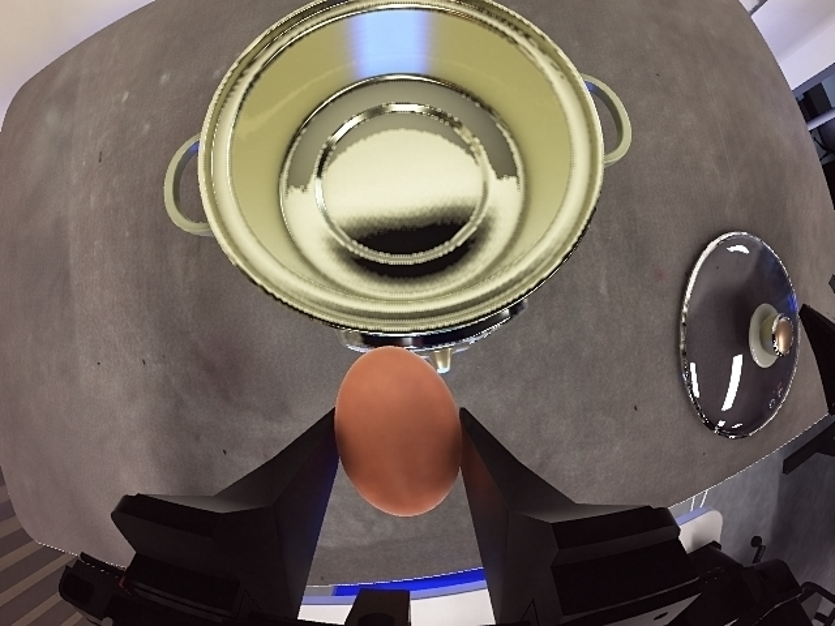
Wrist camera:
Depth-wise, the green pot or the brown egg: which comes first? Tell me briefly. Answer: The brown egg, by the look of it.
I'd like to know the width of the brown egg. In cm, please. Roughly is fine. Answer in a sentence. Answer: It's about 4 cm across.
